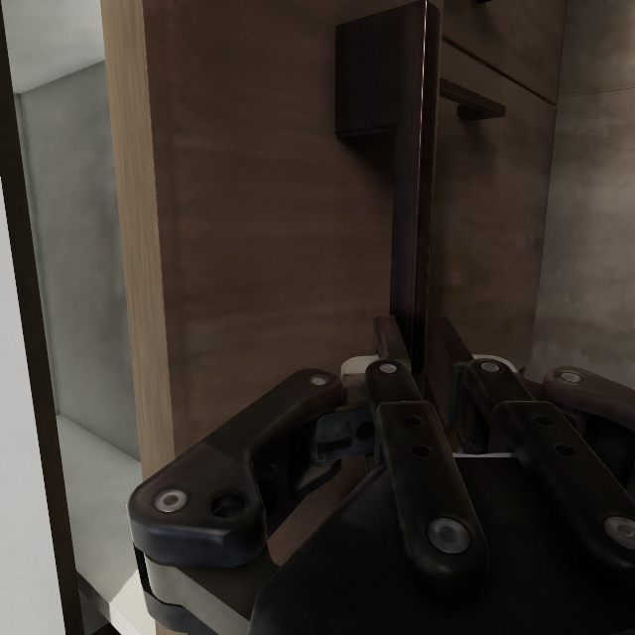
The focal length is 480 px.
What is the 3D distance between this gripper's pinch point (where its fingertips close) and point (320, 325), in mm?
32

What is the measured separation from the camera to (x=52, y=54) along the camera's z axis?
310 millimetres

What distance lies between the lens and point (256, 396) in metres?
0.158

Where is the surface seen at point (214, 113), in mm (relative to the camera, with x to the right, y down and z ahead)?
(-28, -56, 131)

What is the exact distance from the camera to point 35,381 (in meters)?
0.219

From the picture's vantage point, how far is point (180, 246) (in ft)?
0.420

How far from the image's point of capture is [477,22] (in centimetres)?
46.2

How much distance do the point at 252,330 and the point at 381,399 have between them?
0.058m

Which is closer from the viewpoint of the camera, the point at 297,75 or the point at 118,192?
the point at 118,192

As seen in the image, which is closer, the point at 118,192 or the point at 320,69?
the point at 118,192

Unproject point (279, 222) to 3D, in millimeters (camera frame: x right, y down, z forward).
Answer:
(-12, -31, 155)

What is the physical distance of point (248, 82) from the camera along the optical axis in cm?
13.8

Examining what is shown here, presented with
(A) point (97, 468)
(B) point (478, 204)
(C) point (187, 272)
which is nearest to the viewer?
(C) point (187, 272)

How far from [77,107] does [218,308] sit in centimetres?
30.2

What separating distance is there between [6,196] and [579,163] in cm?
81.1

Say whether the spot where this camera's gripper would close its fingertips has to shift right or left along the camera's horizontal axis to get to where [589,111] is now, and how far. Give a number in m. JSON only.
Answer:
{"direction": "right", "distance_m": 0.392}

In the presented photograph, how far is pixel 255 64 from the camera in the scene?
0.457 ft

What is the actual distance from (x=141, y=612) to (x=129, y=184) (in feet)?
0.720

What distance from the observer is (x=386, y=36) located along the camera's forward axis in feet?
0.494

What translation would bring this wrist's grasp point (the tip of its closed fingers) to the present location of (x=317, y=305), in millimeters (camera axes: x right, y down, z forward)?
(-31, -13, 6)

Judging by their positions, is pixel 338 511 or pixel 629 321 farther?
pixel 629 321

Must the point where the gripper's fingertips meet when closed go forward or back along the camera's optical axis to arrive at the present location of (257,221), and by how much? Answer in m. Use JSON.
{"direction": "back", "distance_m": 0.022}

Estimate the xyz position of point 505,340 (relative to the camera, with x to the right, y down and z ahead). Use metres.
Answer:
(0.259, 0.032, 0.661)

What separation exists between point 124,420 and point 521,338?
0.568 metres

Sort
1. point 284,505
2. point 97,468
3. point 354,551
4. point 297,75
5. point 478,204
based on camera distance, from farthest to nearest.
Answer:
1. point 478,204
2. point 97,468
3. point 297,75
4. point 284,505
5. point 354,551

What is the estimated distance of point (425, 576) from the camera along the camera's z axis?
0.218 ft

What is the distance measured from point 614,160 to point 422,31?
744mm
